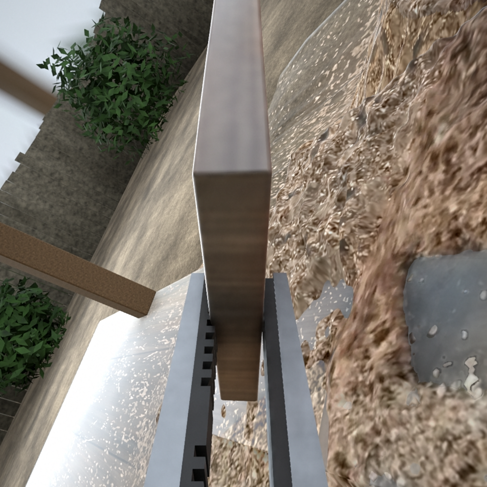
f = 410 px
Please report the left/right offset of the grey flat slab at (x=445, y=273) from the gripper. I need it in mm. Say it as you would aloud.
right one hundred fifty-five millimetres

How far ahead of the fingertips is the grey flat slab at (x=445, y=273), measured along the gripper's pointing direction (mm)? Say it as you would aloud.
one hundred fifty-four millimetres

